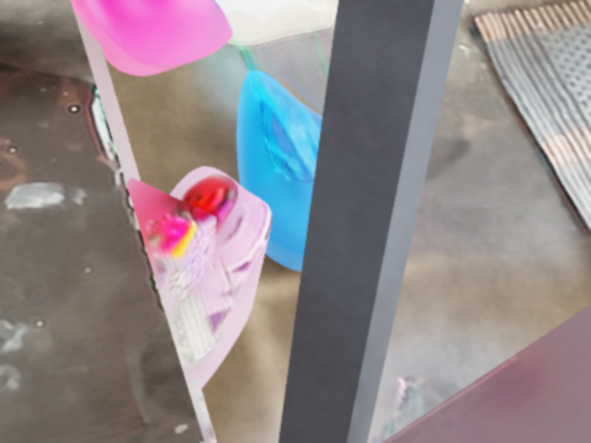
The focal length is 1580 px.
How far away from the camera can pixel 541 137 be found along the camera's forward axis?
1.517 metres

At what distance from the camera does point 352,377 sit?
86.1cm

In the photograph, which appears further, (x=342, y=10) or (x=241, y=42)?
(x=241, y=42)

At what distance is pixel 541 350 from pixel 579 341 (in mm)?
21

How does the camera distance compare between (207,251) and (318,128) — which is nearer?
(207,251)

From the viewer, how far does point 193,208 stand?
2.041ft

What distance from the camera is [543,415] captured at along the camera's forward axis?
2.488 feet

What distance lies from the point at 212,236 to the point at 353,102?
0.393 feet

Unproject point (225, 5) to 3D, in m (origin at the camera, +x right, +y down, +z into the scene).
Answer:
(-0.067, -0.208, 1.520)

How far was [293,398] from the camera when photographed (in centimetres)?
90.5

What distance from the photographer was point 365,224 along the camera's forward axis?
2.514 feet

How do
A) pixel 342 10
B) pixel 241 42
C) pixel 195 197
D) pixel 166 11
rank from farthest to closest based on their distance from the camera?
pixel 241 42 → pixel 166 11 → pixel 342 10 → pixel 195 197

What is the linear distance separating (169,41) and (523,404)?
24.3 centimetres

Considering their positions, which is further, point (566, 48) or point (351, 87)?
point (566, 48)

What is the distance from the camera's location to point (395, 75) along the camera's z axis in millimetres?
686

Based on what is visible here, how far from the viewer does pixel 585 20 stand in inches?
64.31

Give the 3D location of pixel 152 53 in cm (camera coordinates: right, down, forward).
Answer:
(-6.5, -7.6, 71.5)

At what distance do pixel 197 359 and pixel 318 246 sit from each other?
0.195 meters

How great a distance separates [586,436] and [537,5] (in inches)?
37.79

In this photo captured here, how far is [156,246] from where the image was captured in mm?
609

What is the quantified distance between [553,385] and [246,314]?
0.177 meters

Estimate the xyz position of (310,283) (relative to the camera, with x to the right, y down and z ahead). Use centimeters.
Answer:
(0.8, 3.2, 82.1)

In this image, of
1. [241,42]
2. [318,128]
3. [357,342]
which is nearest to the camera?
[357,342]
